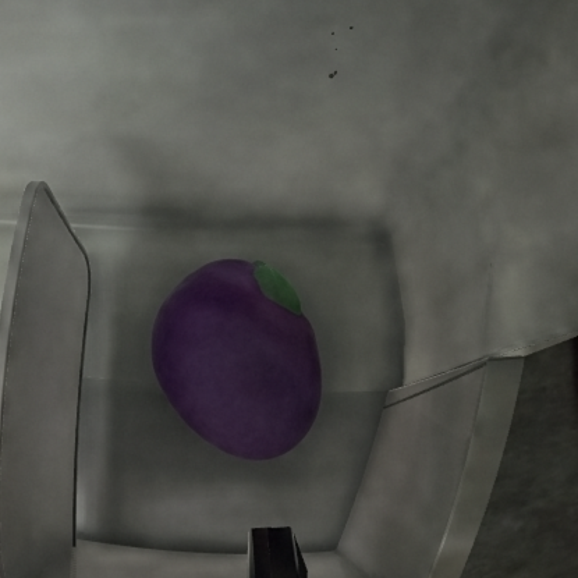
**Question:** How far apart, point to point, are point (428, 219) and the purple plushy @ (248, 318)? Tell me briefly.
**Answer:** Around 9.5 centimetres.

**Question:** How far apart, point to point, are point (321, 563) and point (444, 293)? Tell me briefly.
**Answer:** Around 12.6 centimetres.

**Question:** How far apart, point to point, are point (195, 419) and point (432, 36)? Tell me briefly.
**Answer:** Around 14.8 centimetres.

